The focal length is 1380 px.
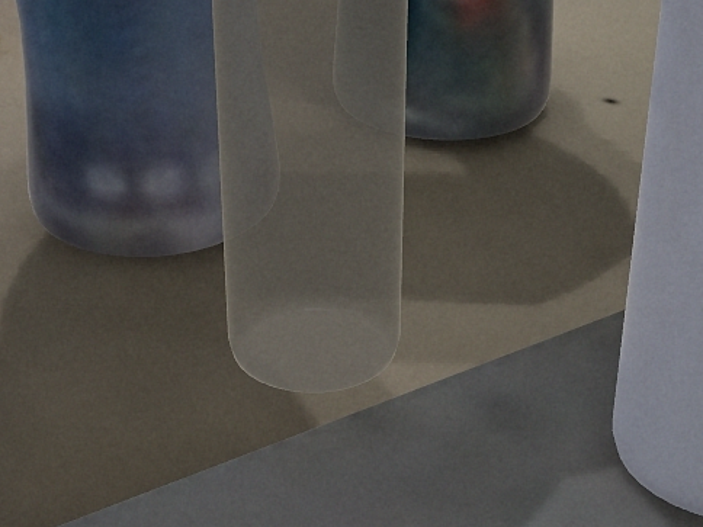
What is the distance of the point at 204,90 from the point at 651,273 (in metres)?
0.20

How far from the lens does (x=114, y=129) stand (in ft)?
1.24

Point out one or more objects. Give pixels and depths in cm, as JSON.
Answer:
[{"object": "slim translucent bottle", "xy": [308, 189], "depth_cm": 18.7}]

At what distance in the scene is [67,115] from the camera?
0.38 meters

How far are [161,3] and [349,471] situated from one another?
180 mm

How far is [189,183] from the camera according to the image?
389 mm

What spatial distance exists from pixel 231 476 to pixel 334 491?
0.02 meters

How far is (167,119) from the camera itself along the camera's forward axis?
37.9cm

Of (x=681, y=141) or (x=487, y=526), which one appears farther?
(x=487, y=526)

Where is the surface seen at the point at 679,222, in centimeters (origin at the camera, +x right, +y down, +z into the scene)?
(4.6, -0.6, 19.5)

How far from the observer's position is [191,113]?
1.251ft

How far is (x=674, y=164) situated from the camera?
0.19 m

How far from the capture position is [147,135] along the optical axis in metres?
0.38

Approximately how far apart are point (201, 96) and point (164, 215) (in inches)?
1.42

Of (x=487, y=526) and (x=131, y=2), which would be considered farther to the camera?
(x=131, y=2)

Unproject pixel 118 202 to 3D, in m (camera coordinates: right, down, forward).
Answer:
(-0.066, -0.017, 0.389)

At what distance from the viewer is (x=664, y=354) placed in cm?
20.5
